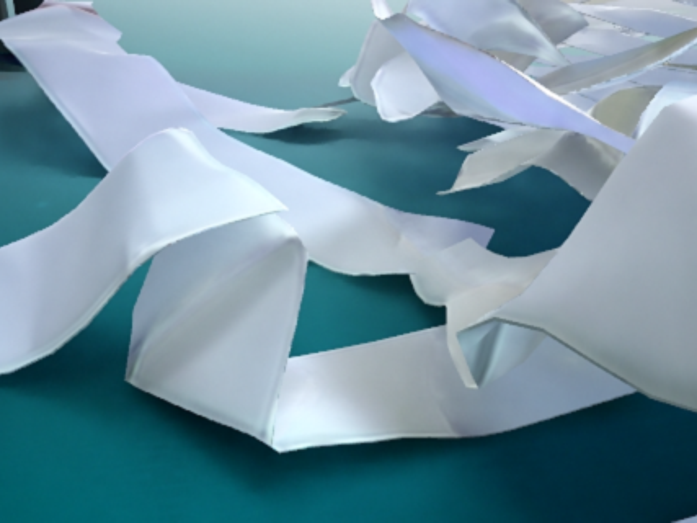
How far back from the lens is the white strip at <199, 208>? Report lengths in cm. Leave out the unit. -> 16.4
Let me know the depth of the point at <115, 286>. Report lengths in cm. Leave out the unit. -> 16.5
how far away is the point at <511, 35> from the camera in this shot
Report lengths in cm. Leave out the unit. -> 27.4
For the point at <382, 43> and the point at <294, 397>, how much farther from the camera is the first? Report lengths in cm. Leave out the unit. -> 16.6
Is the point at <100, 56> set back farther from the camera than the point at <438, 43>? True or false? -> True.
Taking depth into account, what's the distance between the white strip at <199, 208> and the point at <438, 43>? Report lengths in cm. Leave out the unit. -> 6.1
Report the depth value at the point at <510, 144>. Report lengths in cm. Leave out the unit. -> 26.8
